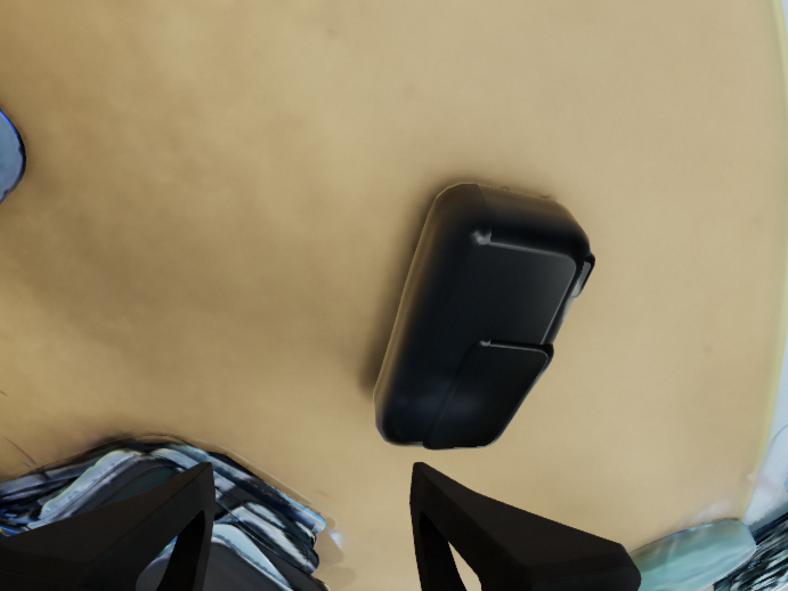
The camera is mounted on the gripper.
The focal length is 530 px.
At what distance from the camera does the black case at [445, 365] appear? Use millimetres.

Roughly 179 mm.

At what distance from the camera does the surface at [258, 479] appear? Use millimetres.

Roughly 277 mm.

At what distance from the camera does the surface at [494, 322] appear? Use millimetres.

Roughly 166 mm.

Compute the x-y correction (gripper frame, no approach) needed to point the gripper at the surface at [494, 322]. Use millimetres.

It's 59 mm to the right and 34 mm up.

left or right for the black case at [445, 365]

From what I can see, right.

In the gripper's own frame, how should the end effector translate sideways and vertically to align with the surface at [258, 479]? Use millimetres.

The alignment correction needed for the surface at [258, 479] in the gripper's own frame is 32 mm to the left and 83 mm down.

